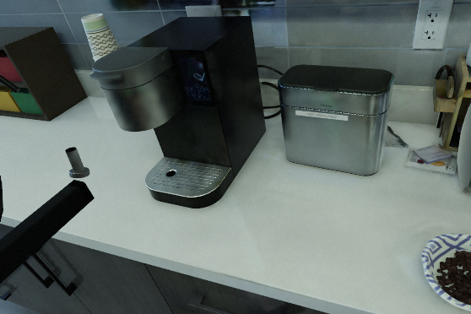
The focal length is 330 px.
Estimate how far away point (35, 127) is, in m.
1.175
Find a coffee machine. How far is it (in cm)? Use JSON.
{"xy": [217, 63], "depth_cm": 67.6}
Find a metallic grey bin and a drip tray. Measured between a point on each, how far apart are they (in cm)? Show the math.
Metallic grey bin: at (340, 138), depth: about 74.9 cm
Drip tray: at (175, 181), depth: about 78.6 cm
Offset in the image plane: about 39.6 cm
Depth offset = 78.6 - 74.9 = 3.7 cm
Straight-line distance = sqrt(offset in the image plane^2 + depth offset^2) = sqrt(39.6^2 + 3.7^2) = 39.8 cm
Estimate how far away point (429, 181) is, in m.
0.754
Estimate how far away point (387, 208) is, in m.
0.703
